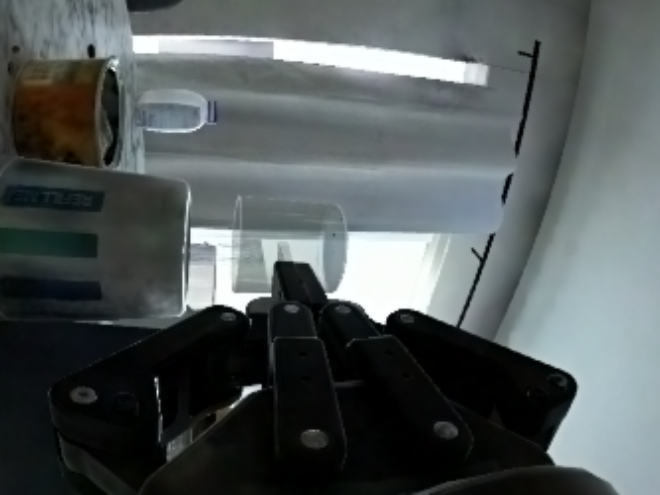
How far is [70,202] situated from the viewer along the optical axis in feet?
0.520

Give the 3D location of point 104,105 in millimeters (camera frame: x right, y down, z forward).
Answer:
(-171, -110, 306)

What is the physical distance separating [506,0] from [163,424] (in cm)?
207.1

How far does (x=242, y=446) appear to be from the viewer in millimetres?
77

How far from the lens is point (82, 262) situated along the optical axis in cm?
15.8

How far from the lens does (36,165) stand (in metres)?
0.167

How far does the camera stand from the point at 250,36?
5.024 ft

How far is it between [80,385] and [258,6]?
167.8cm

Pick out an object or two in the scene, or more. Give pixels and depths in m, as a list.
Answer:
- blue capped white bottle (195, 111): 0.680 m
- silver metal container (48, 226): 0.153 m

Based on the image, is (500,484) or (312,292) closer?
(500,484)

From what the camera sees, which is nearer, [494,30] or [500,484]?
[500,484]

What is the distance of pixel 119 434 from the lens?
0.071 metres

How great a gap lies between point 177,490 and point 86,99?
0.806 ft

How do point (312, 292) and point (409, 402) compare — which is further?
point (312, 292)

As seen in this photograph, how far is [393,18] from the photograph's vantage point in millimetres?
1615

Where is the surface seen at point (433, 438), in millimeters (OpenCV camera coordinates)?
(20, 34, 77)

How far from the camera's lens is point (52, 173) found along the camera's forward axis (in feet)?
0.542

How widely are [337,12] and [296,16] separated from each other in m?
0.162
